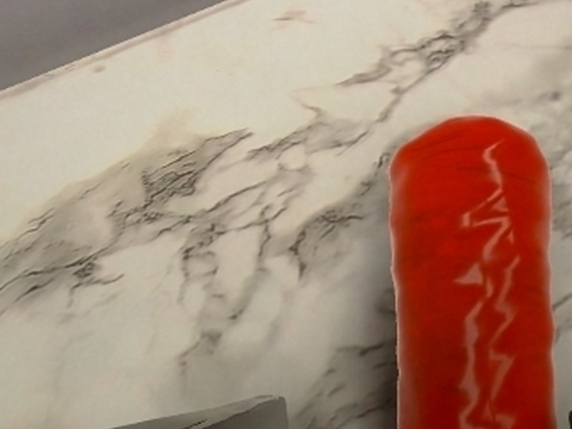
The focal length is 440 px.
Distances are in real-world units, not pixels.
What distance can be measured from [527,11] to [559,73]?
40 mm

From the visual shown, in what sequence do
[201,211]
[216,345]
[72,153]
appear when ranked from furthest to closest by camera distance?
[72,153] > [201,211] > [216,345]

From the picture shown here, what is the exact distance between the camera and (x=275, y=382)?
4.77 inches

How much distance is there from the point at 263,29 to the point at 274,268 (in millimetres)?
112

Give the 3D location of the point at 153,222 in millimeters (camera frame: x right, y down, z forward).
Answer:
(-40, 2, 153)

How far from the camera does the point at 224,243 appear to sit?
0.472 ft

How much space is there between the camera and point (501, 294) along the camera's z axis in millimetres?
85

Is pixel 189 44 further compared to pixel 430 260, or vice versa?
pixel 189 44

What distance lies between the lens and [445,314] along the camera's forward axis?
88mm

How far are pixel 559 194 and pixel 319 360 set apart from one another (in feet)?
0.301

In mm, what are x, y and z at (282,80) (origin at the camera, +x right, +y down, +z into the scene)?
(0, -54, 174)

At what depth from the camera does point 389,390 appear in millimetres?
114

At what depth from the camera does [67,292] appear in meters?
0.146

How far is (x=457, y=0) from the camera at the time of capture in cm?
18.2

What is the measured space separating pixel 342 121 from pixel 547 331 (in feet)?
0.332

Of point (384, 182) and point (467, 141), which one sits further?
point (384, 182)

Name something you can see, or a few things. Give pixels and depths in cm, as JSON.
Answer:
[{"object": "orange red fake food", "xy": [467, 297], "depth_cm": 8.7}]

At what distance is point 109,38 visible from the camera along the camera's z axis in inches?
8.27
